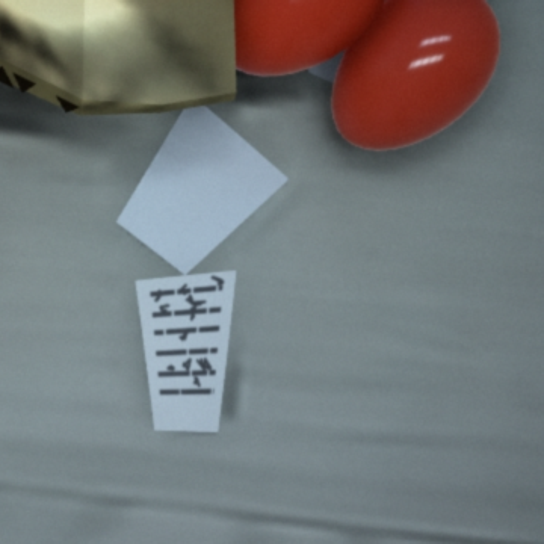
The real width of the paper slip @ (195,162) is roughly 3 centimetres.
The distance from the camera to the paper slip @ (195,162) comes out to 53 centimetres.
